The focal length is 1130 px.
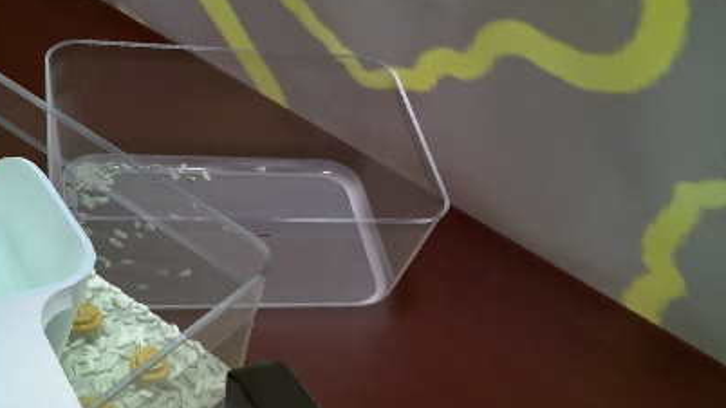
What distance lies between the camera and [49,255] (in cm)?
25.8

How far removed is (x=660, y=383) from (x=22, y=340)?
0.937 ft

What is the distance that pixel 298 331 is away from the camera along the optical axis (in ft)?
1.365

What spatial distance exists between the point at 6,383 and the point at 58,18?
365 mm

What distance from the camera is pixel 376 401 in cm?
39.7

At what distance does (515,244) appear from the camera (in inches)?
18.95

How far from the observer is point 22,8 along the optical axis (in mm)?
543

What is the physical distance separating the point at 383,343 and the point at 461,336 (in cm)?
3.2

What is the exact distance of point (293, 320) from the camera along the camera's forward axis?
0.420 m

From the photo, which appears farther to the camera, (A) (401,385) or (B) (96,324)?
(A) (401,385)

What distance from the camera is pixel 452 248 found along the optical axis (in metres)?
0.471

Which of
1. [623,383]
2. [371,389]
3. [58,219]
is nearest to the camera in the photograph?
[58,219]

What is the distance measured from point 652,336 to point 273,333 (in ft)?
0.511

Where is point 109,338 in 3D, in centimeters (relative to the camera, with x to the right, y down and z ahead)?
(-6.4, 3.4, 28.4)

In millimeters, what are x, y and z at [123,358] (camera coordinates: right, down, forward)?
(-59, 38, 278)

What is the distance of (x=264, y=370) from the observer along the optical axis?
0.535 feet

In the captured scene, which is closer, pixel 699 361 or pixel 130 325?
pixel 130 325

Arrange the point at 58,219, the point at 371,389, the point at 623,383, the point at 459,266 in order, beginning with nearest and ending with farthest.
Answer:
the point at 58,219 → the point at 371,389 → the point at 623,383 → the point at 459,266

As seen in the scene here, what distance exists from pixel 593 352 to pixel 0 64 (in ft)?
0.939

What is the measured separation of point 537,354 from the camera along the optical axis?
432 millimetres

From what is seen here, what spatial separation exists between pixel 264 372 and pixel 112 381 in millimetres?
120

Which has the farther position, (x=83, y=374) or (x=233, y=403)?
(x=83, y=374)

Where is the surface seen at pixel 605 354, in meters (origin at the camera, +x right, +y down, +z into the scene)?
(0.095, 0.059, 0.440)
